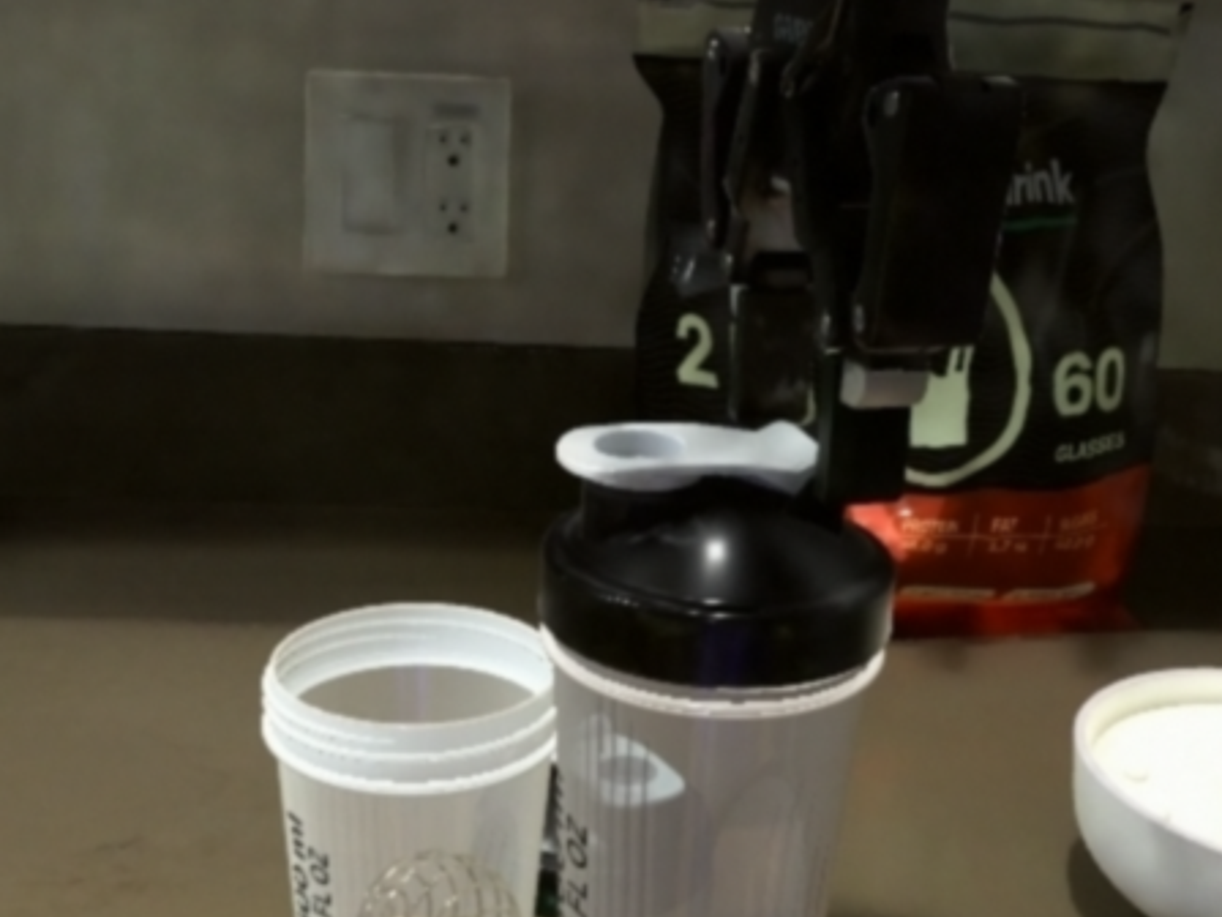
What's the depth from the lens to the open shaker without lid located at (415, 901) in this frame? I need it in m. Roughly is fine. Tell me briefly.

Somewhere near 0.49 metres.

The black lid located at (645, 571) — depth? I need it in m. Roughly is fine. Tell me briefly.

Around 0.41 metres.

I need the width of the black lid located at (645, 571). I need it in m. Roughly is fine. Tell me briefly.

Roughly 0.09 metres.

